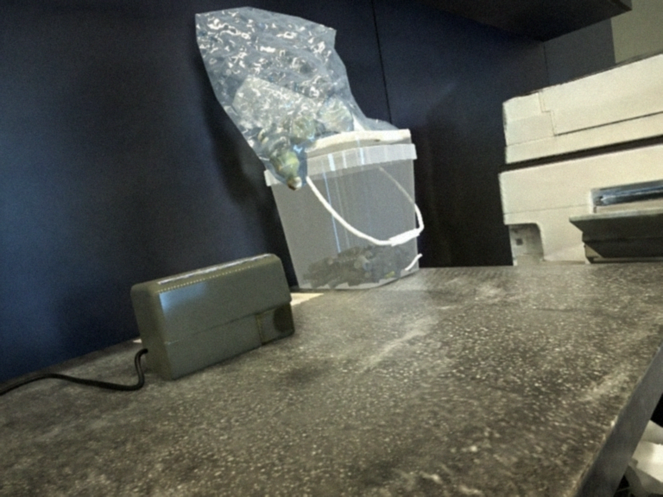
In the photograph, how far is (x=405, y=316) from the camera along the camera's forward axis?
0.552 metres

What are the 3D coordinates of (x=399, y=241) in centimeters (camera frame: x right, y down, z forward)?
(11.1, -1.2, 74.7)

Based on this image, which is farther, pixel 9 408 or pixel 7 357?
pixel 7 357

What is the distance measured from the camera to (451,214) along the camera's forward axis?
4.391 ft

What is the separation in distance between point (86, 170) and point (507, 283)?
612mm

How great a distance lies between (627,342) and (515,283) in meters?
0.256

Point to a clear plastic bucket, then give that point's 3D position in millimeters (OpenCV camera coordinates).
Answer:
[356,182], at (39, -102, 706)

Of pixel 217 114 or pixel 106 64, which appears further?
pixel 217 114

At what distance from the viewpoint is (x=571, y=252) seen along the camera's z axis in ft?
3.212

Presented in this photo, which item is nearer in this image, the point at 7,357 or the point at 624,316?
the point at 624,316

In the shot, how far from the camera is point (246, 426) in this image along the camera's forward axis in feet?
1.095

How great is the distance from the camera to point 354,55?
3.517 ft

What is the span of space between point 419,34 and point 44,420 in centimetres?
124.4

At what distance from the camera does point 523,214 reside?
103.7cm

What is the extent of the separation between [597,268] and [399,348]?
35.0 centimetres

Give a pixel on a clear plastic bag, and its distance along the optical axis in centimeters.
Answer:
(282, 86), 72.9 centimeters

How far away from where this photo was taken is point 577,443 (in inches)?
9.66

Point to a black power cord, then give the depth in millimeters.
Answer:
[83,381], 489 millimeters

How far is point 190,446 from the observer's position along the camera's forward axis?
1.044ft

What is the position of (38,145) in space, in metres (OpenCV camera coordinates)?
(-0.393, -0.138, 0.614)
